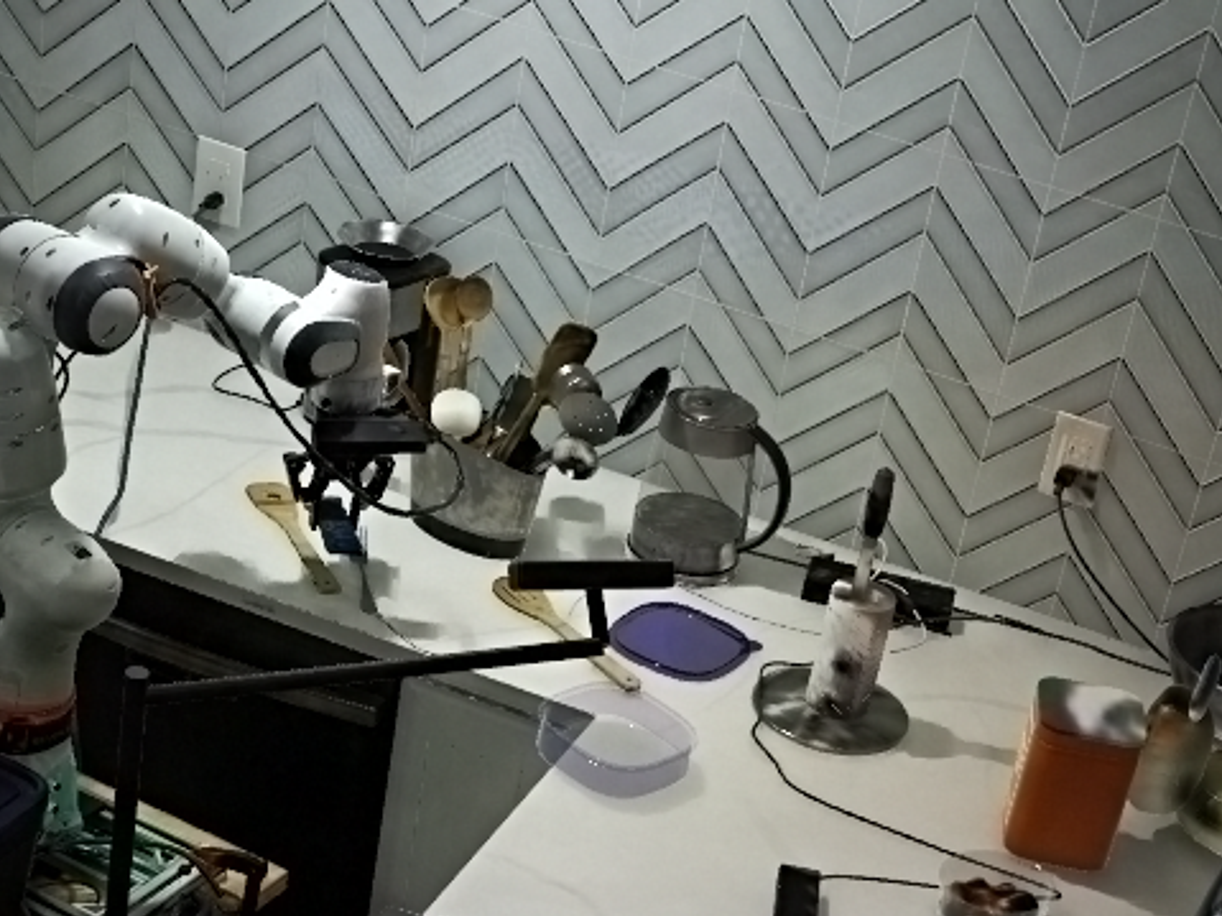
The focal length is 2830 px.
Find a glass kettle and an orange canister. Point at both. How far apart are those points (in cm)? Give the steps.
Glass kettle: pixel (707, 458), depth ~ 373.6 cm
Orange canister: pixel (1072, 738), depth ~ 329.7 cm
Gap in the image plane ~ 56.5 cm
Depth gap = 373.6 - 329.7 = 43.9 cm
Straight-line distance = sqrt(gap in the image plane**2 + depth gap**2) = sqrt(56.5**2 + 43.9**2) = 71.6 cm
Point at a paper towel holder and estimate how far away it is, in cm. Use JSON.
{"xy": [878, 738], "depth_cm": 355.3}
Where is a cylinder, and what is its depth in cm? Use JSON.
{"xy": [861, 623], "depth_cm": 348.8}
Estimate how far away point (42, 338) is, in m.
3.06
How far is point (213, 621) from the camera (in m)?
3.68
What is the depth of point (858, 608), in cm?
347.9
